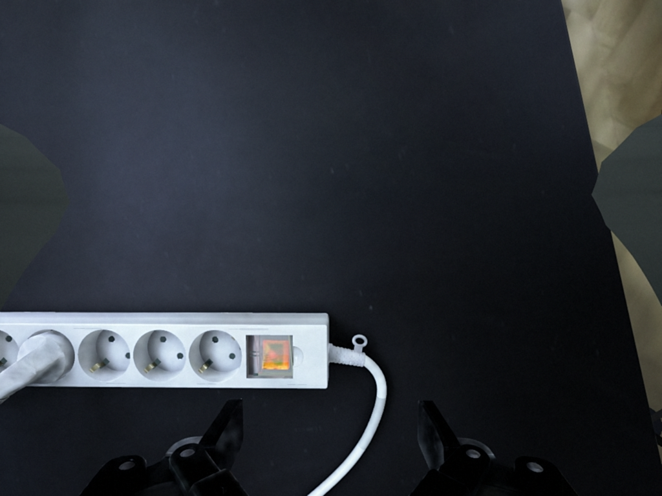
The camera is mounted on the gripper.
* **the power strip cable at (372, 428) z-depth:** 27.3 centimetres
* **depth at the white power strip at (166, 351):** 26.2 centimetres
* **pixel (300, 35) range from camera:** 27.2 centimetres
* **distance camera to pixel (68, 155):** 27.9 centimetres
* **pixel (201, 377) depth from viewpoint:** 24.5 centimetres
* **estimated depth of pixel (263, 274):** 28.1 centimetres
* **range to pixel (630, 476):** 28.3 centimetres
